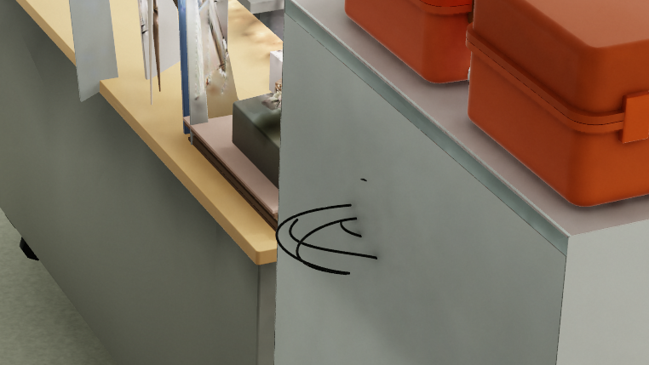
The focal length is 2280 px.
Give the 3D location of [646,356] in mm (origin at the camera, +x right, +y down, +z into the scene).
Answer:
(464, 252, 3288)

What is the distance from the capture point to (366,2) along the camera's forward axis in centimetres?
368.0

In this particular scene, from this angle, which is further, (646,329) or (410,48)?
(410,48)

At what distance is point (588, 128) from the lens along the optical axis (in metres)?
3.12

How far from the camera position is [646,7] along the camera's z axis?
10.575ft

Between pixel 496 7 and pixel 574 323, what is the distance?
1.541ft

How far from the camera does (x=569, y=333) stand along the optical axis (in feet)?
10.50

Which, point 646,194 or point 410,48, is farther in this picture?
point 410,48

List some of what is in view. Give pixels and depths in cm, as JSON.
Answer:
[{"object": "black cable", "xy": [338, 252], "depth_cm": 368.4}]

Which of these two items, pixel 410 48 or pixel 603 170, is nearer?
pixel 603 170

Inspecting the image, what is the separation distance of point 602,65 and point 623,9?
155 millimetres

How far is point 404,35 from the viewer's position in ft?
11.74

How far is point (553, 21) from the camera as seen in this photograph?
10.394 ft

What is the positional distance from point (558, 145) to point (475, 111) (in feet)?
0.77

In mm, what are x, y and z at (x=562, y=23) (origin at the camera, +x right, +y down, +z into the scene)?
(330, -221, 3162)

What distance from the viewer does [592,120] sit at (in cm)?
311.8

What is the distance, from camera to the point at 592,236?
10.305 ft

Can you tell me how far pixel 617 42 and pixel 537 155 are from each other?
22.8 centimetres
